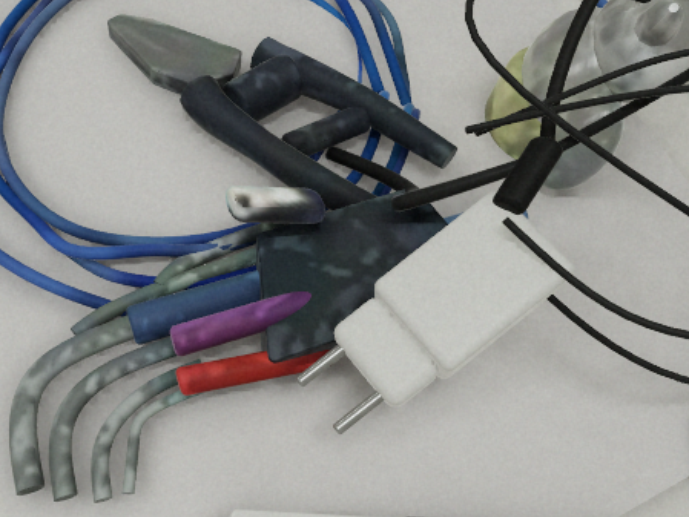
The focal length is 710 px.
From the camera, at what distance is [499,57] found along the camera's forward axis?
347mm

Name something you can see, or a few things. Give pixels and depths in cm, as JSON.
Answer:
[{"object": "pliers", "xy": [171, 49], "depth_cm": 30.1}]

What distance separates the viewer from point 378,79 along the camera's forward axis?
1.055ft

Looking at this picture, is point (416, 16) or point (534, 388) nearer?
point (534, 388)

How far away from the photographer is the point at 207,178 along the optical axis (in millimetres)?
287

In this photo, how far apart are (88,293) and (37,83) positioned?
10.6cm

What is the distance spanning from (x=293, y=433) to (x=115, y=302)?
3.09 inches

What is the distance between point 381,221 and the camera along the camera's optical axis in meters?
0.263

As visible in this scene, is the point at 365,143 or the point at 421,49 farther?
the point at 421,49

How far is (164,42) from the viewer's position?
0.303m

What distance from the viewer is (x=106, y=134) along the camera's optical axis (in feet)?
0.946

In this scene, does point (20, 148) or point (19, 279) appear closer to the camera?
point (19, 279)

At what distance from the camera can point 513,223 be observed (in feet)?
0.732

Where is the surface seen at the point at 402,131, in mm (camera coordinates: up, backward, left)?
(51, -294, -23)

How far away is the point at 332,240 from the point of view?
260mm

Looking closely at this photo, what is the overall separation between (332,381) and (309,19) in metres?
0.177

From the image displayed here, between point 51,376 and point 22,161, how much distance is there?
95 mm

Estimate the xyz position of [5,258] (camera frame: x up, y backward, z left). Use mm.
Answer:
(0, -246, 123)
